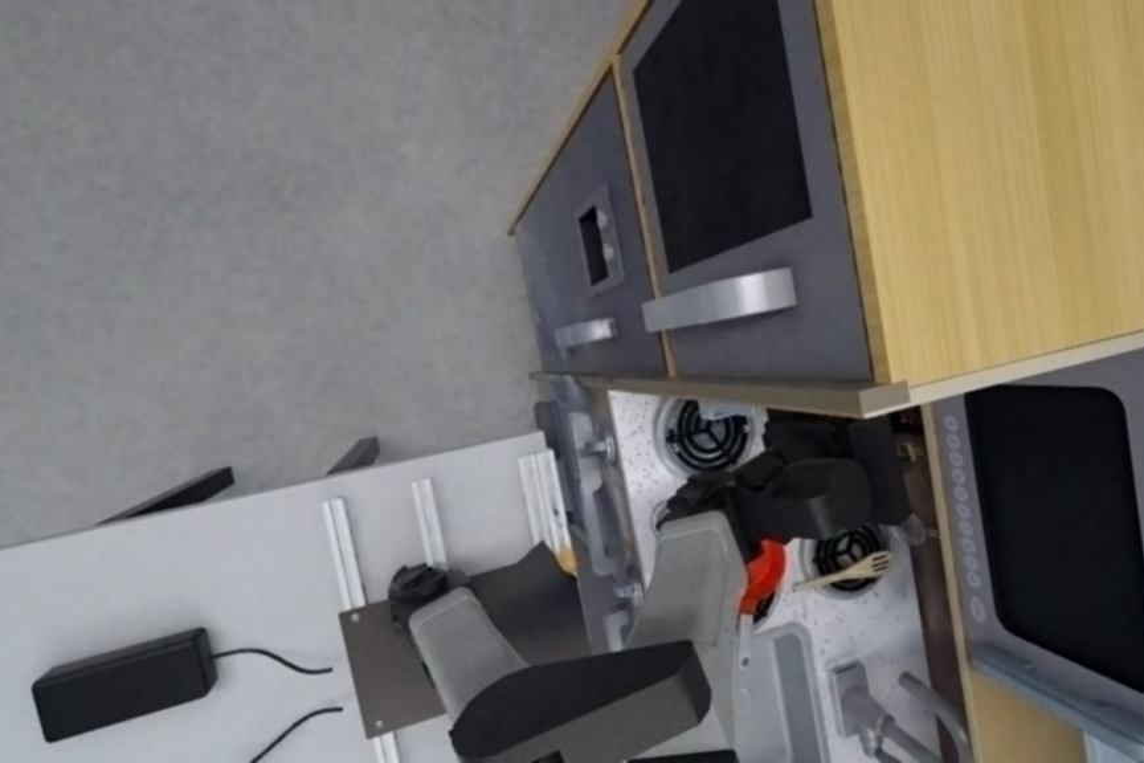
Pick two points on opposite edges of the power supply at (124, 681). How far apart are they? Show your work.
Real span ≈ 6.3 cm
Edges: (115, 650), (135, 717)
Span in pixels = √((135 − 115)² + (717 − 650)²) = 70 px
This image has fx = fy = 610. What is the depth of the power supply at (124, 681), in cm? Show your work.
Distance from the camera = focal length × real span / span in pixels = 610 × 6.3 / 70 = 54.9 cm
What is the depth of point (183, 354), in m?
1.147
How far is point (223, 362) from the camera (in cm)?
116.5
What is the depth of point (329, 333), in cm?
121.2
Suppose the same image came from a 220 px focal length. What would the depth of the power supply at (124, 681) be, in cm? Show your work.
Distance from the camera = focal length × real span / span in pixels = 220 × 6.3 / 70 = 19.8 cm
